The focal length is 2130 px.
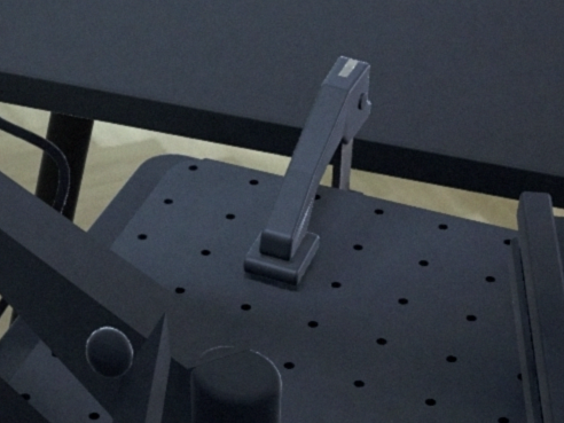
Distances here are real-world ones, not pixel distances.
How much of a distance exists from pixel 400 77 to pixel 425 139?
59 mm

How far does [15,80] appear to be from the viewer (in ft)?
3.46

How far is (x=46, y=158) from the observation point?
6.121ft

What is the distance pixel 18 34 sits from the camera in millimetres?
1085

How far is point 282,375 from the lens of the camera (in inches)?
34.21

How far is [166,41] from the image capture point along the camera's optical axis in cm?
109.1

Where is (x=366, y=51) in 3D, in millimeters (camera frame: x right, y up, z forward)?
(43, 82, 1099)

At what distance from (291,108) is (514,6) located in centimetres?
17.1

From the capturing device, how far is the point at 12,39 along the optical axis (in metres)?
1.08

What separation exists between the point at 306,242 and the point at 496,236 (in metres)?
0.09

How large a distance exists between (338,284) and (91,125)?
95.1 centimetres

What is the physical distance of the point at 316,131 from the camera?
3.109 ft

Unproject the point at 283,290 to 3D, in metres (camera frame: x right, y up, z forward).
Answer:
(0.001, -0.034, 0.917)

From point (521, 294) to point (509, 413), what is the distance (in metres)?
0.06

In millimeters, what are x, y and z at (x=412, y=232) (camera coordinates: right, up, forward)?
(58, -9, 959)

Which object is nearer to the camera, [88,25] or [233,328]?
[233,328]

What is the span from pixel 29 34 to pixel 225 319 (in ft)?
0.83

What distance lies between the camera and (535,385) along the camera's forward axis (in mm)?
850

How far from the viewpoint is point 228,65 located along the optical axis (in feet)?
3.53
